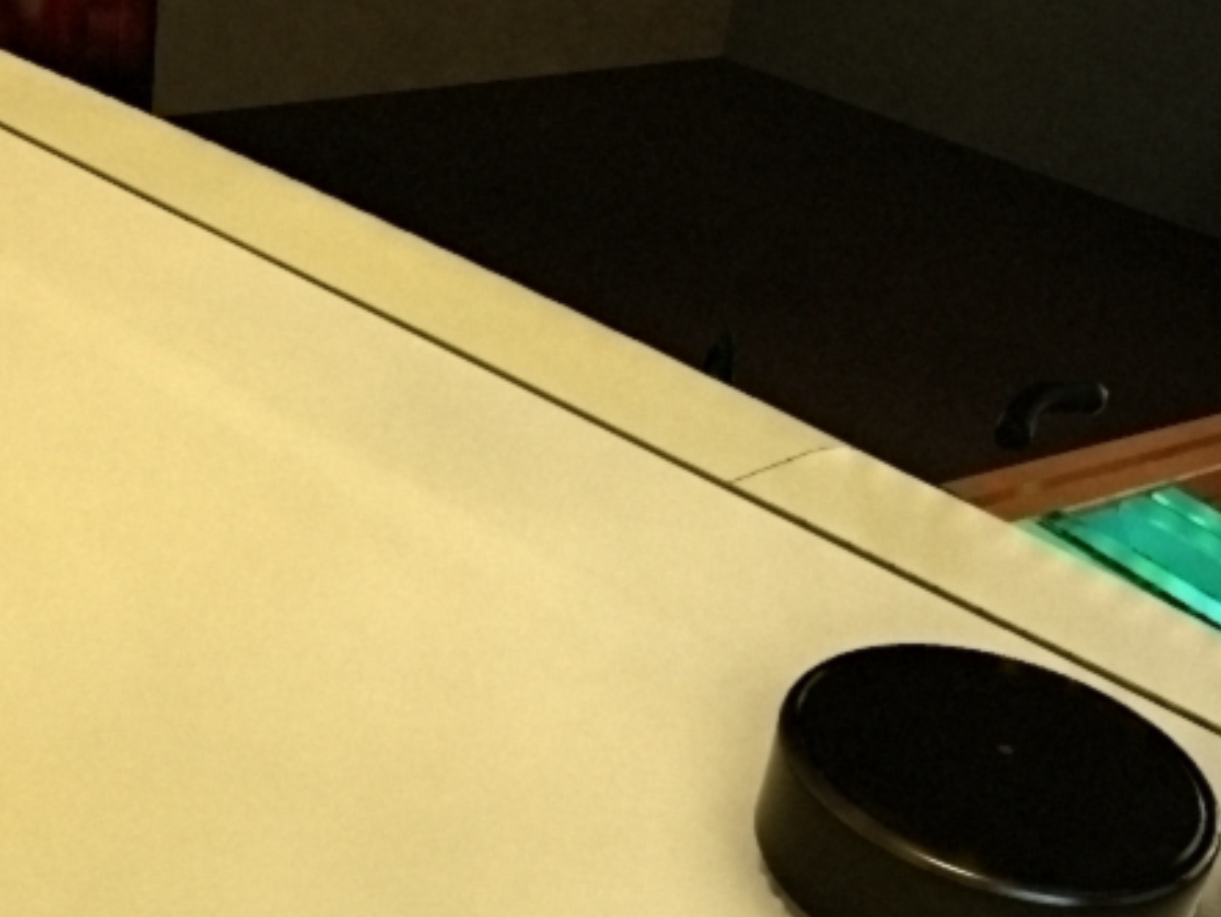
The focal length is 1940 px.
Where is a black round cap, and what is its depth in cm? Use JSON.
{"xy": [1059, 794], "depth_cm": 20.8}
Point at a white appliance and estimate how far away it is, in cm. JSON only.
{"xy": [1067, 611], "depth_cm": 28.2}
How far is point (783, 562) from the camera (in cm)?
28.0
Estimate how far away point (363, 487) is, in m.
0.279
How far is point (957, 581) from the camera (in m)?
0.284
